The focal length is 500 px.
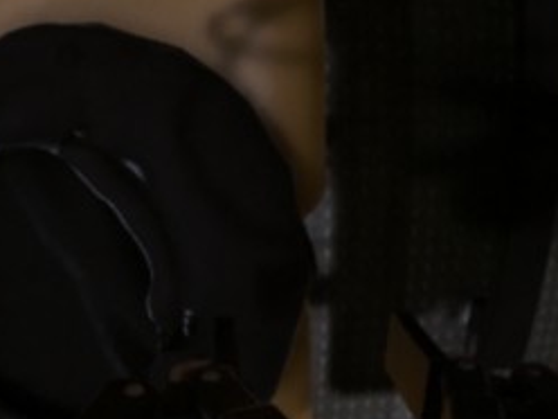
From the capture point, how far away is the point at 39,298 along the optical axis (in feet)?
0.663

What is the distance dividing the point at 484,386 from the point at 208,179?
0.384 feet

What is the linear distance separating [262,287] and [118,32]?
0.117 m

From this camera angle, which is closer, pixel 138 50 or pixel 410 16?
pixel 138 50

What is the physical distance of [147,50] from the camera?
0.601ft

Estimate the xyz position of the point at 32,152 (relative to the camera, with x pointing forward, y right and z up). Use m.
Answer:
(0.180, -0.095, 0.025)

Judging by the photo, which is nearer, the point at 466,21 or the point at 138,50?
the point at 138,50

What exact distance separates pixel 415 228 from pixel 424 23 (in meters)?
0.289

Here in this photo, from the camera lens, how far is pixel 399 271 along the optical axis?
71.5 centimetres

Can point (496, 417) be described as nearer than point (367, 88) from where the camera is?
Yes

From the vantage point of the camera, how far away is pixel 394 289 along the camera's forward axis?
28.34 inches

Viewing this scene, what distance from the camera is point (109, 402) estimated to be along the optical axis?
101 mm

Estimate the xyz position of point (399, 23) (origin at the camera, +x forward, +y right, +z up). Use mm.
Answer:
(649, 167, 256)

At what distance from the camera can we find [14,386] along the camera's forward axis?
0.678 feet

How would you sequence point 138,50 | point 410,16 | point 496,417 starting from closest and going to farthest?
point 496,417
point 138,50
point 410,16

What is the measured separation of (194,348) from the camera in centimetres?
20.3

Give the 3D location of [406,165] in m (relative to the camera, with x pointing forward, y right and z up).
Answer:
(0.687, 0.177, 0.063)

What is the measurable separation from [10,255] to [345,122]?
53.1cm

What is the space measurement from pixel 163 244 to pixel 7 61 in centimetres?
9.4

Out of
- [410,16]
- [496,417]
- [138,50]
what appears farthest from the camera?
[410,16]

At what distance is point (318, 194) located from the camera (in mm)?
235

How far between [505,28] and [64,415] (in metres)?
0.731

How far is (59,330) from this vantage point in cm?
20.8
